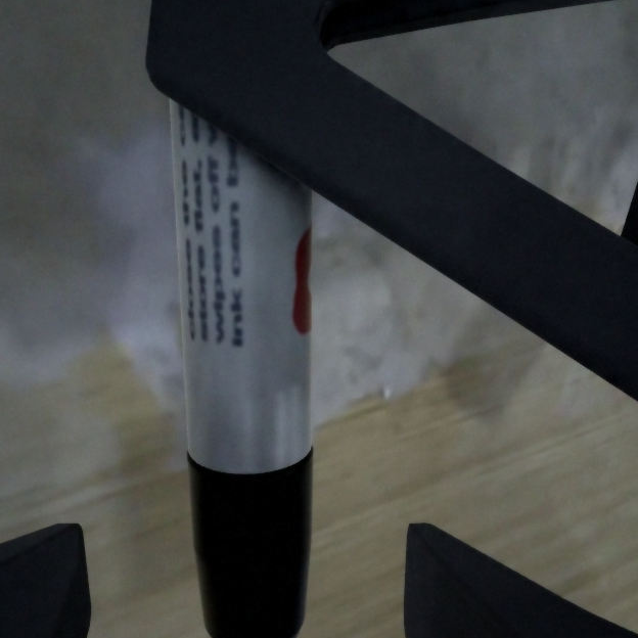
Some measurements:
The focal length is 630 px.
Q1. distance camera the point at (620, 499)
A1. About 246 millimeters

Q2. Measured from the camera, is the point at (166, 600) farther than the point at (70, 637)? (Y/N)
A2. Y

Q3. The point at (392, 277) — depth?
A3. About 179 millimeters

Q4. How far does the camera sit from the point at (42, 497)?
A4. About 150 millimeters

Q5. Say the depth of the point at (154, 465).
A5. About 161 millimeters

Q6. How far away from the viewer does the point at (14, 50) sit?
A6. About 128 millimeters

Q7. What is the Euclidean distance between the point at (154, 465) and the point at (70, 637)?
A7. About 91 millimeters

